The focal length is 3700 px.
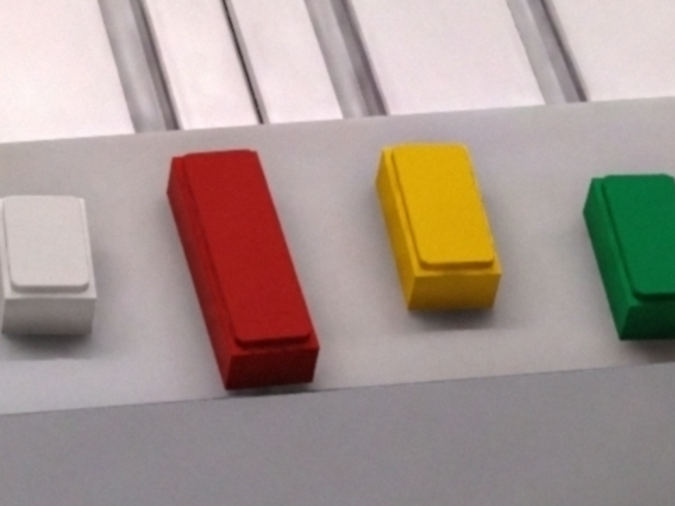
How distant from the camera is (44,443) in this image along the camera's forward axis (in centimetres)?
62.1

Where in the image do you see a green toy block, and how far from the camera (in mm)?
(667, 301), 657 mm

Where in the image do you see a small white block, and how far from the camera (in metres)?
(39, 266), 0.638 metres

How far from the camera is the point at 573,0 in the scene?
0.724 meters

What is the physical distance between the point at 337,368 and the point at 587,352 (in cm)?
4.6

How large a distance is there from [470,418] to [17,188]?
0.308 feet

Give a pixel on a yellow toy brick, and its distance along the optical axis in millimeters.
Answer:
(432, 194), 664 millimeters

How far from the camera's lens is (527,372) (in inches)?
25.69

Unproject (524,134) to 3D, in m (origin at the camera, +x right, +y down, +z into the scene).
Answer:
(0.035, -0.022, 0.694)

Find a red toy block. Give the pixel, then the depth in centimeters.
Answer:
(203,193), 65.6 centimeters

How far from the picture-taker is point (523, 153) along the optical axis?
2.266 ft

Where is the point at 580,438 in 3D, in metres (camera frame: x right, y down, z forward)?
(0.042, 0.032, 0.640)

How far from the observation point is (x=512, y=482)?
0.630 meters

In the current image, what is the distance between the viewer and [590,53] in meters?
0.714

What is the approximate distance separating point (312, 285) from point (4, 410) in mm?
64

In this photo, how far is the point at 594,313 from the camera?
665 millimetres

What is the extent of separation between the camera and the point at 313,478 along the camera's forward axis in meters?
0.625

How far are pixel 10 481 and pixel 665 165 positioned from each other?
151 millimetres
